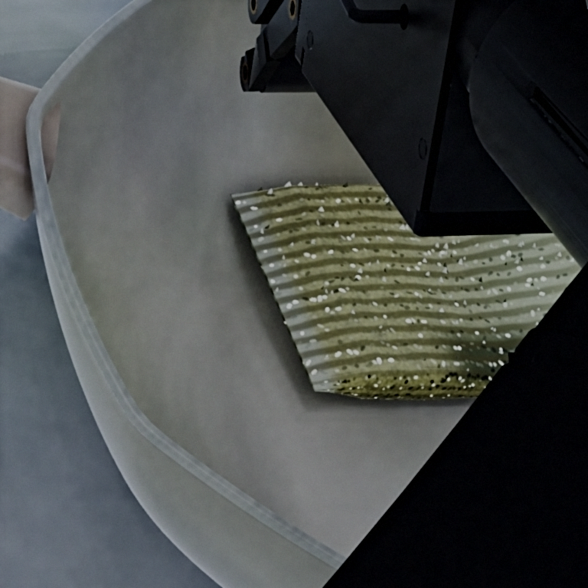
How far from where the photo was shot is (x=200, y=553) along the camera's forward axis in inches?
21.06

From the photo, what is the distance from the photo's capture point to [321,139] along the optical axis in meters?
0.717

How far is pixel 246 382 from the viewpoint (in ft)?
2.152

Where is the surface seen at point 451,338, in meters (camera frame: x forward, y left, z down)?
(0.674, -0.051, 0.014)

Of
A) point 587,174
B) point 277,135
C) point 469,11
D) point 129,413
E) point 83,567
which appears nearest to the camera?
point 587,174

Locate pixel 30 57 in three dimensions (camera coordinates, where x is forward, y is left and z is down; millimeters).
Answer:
(706, 89, -80)

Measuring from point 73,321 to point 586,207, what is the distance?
213 millimetres

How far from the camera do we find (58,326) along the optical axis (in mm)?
685

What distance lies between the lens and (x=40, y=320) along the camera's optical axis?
2.244ft

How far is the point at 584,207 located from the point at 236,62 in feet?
1.158

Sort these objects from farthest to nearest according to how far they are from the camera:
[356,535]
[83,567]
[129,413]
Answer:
[83,567] → [356,535] → [129,413]

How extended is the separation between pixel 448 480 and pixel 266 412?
0.404m

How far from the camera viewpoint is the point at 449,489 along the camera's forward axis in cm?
24.4

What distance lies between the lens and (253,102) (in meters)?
0.701

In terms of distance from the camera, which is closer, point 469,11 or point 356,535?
point 469,11

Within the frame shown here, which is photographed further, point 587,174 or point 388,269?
point 388,269

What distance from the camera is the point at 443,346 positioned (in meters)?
0.670

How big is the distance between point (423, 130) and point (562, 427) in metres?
0.192

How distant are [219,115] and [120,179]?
5.7 centimetres

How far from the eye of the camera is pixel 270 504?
0.620 meters

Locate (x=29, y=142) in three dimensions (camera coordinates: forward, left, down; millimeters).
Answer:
(575, 73, -42)

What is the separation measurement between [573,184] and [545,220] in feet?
0.068

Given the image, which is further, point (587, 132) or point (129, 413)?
point (129, 413)
